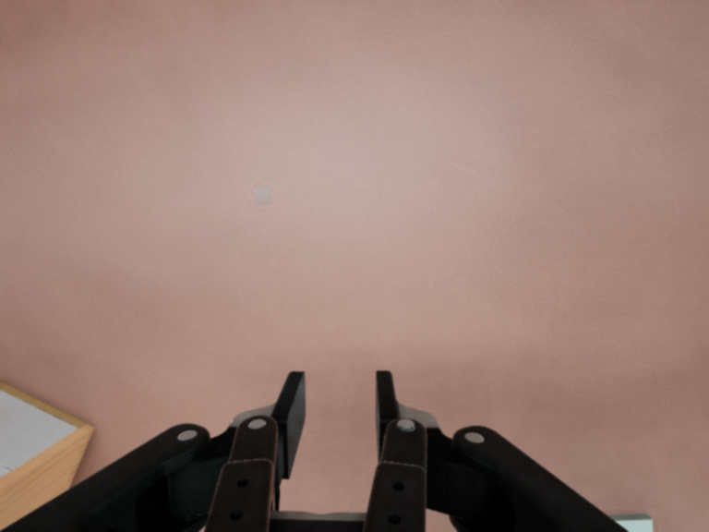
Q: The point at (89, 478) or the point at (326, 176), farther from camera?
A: The point at (326, 176) is the more distant one.
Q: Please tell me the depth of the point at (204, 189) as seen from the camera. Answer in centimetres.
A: Maybe 51.9 cm.
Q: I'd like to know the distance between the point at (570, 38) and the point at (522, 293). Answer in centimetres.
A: Around 31.7 cm.
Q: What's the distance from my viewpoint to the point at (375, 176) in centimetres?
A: It's 50.3 cm away.
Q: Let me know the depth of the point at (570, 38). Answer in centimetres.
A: Depth: 47.6 cm.
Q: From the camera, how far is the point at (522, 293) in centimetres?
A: Close to 50.2 cm.
